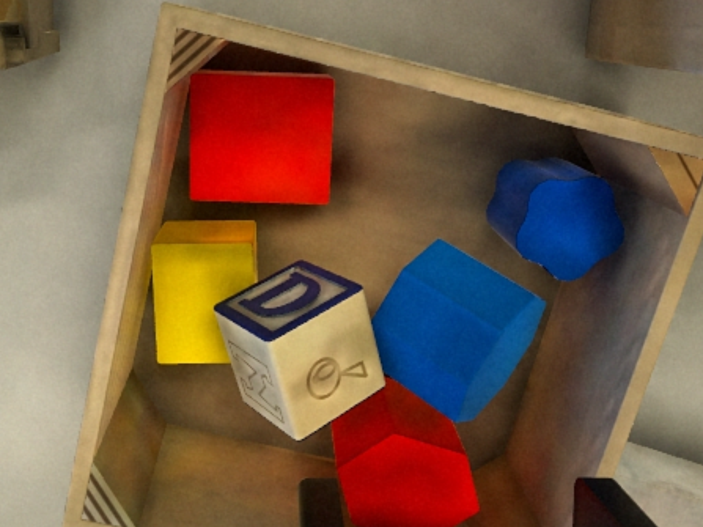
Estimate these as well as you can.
[request] Camera distance of the letter cube at x=313, y=312, in meters? No need to be exact.
[reply] 0.20m
[request] What depth would a depth sensor at the camera report for pixel x=412, y=305, in meters? No need to be exact.
[reply] 0.21m
[request] Camera-to-pixel x=678, y=502 range, in meters? No need to be exact.
[reply] 0.26m
[request] Is pixel x=483, y=327 less than 0.5m away from where the picture was taken? True or false?
[reply] True
[request] How far into the scene is the blue star block at x=552, y=227, counting from the camera, in meters? No need to be exact.
[reply] 0.22m
[request] Estimate depth: pixel x=426, y=222. I need it in meters. No need to be exact.
[reply] 0.25m
